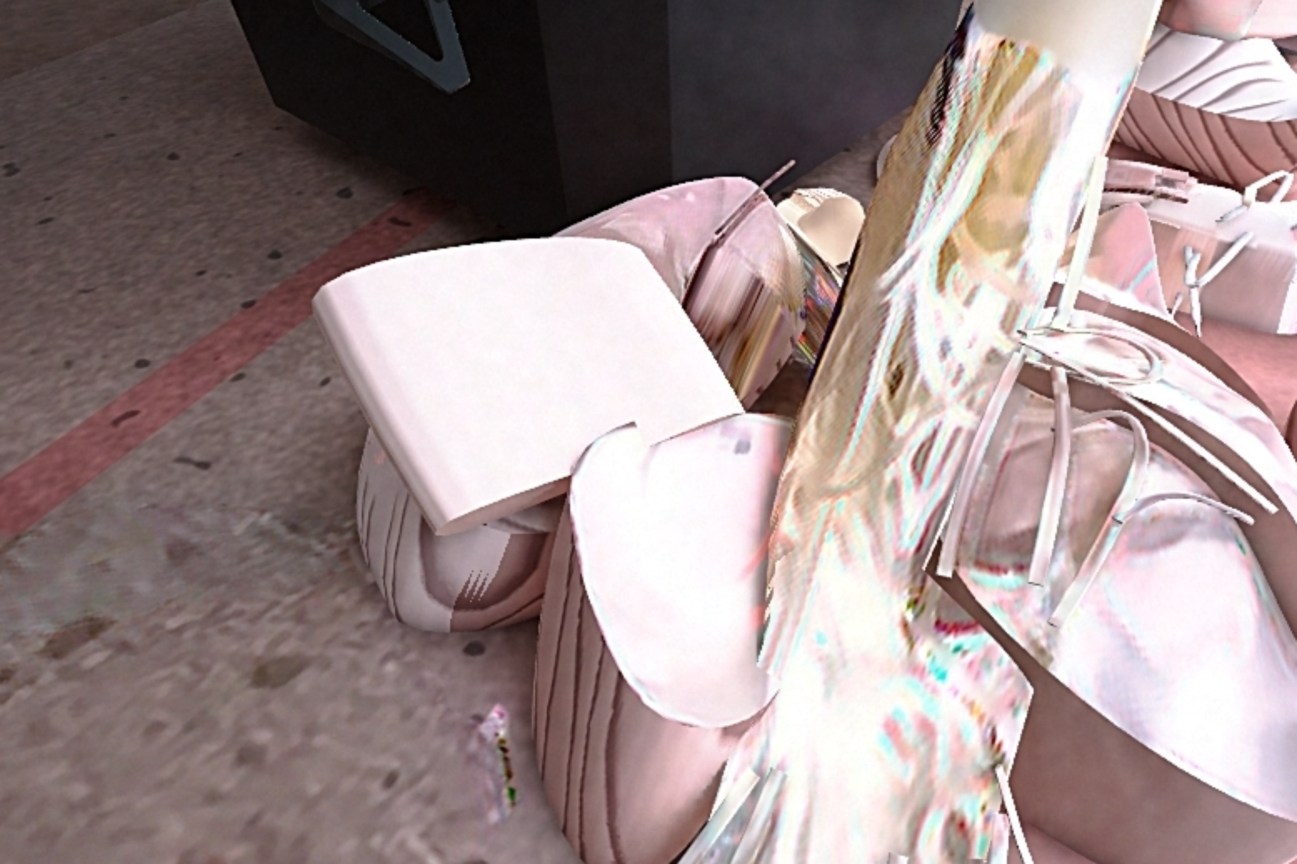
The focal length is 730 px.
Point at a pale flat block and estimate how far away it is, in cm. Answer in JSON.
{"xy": [429, 354], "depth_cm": 37.5}
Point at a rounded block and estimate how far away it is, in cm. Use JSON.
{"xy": [612, 746], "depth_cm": 33.2}
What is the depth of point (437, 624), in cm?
45.3
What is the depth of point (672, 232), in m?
0.51
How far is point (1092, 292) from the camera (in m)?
0.46
